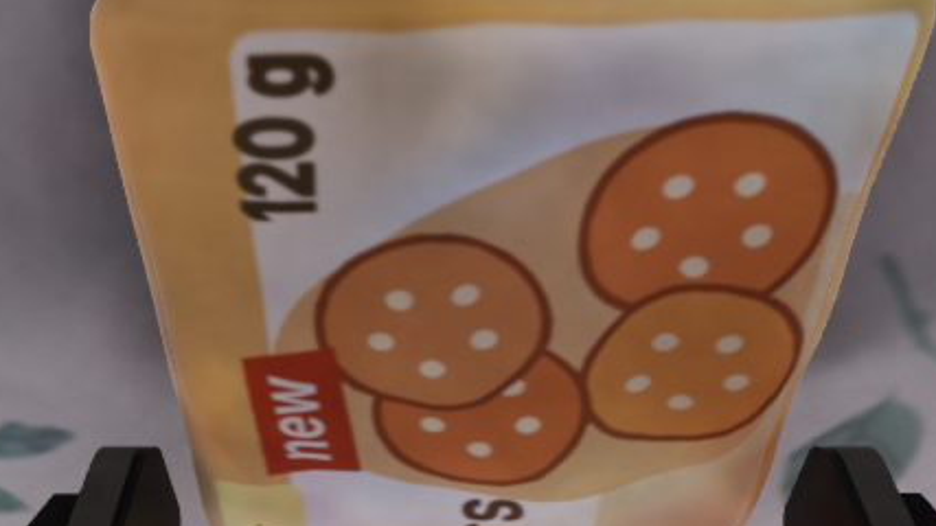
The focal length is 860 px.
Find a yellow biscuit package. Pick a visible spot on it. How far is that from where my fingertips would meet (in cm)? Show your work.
Where the fingertips would meet: at (481, 444), depth ≈ 12.1 cm
Yellow biscuit package: at (538, 393), depth ≈ 9.6 cm
Forward = object depth − fingertip depth = 9.6 − 12.1 = -2.5 cm
Right of the fingertips ≈ 0.5 cm
Down from the fingertips ≈ -1.4 cm
Distance = √(forward² + right² + down²) = √((-2.5)² + 0.5² + (-1.4)²) = 2.9 cm
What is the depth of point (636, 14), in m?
0.071
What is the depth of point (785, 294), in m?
0.089
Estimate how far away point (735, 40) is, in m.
0.072
